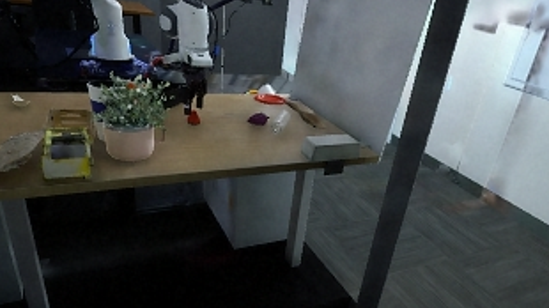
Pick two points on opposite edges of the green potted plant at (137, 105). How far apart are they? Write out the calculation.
Physical size: about 16.9 cm
Opposite edges: (99, 98), (167, 111)
Size in the image = sqrt((167 - 99)^2 + (111 - 98)^2) = 69 px
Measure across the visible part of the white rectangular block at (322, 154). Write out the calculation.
Physical size: about 19.5 cm
Opposite edges: (302, 154), (359, 154)
Size in the image = 359 - 302 = 57 px
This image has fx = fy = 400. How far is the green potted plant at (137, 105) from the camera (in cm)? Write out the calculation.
Distance from the camera = focal length * physical size / size in the image = 400 * 16.9 / 69 = 98.0 cm
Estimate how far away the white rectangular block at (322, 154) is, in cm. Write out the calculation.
Distance from the camera = focal length * physical size / size in the image = 400 * 19.5 / 57 = 136.8 cm
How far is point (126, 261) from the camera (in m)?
1.816
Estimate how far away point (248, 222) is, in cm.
192.9
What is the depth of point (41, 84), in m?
1.583
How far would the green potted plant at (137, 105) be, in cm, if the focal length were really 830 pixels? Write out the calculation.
Distance from the camera = focal length * physical size / size in the image = 830 * 16.9 / 69 = 203.3 cm
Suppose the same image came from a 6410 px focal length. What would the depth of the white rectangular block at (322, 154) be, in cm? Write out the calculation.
Distance from the camera = focal length * physical size / size in the image = 6410 * 19.5 / 57 = 2192.9 cm
